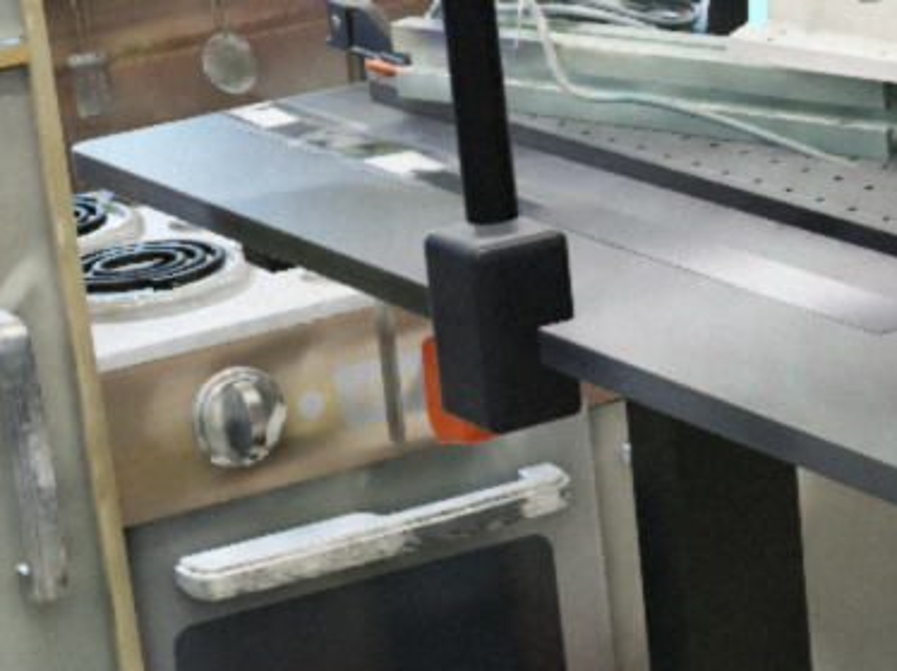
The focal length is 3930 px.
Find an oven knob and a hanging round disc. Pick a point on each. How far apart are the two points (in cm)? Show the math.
Oven knob: at (243, 427), depth ≈ 220.9 cm
Hanging round disc: at (219, 65), depth ≈ 252.7 cm
Offset in the image plane ≈ 24.5 cm
Depth offset = 252.7 - 220.9 = 31.8 cm
Straight-line distance = √(offset in the image plane² + depth offset²) = √(24.5² + 31.8²) = 40.1 cm
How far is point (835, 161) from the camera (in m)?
1.755
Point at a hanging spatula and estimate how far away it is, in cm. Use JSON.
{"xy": [99, 82], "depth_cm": 249.4}
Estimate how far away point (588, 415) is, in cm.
233.3
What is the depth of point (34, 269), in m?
2.160
